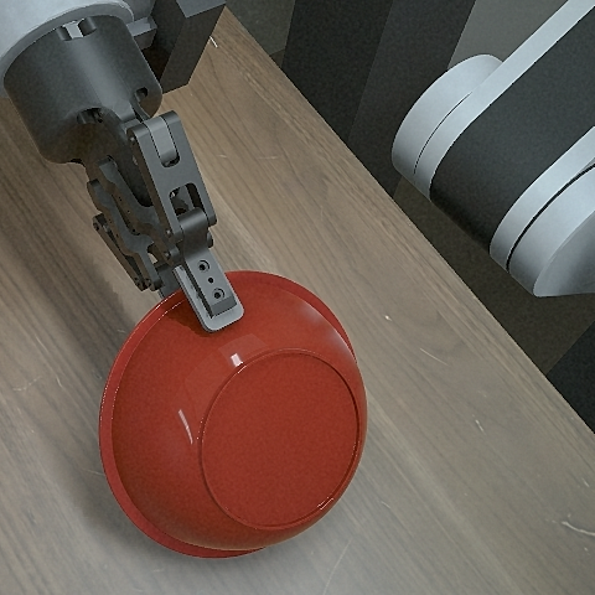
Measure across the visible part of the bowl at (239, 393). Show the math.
Physical span: about 14.5 cm
Edges: (101, 460), (359, 370)
Apparent span = sqrt((359 - 101)^2 + (460 - 370)^2) = 273 px
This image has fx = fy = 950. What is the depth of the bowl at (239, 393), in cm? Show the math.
Depth = focal length * physical span / apparent span = 950 * 14.5 / 273 = 50.5 cm
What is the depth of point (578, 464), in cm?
59.6
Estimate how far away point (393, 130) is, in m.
1.209
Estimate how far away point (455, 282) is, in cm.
65.8
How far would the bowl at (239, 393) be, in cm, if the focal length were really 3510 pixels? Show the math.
Depth = focal length * physical span / apparent span = 3510 * 14.5 / 273 = 186.4 cm
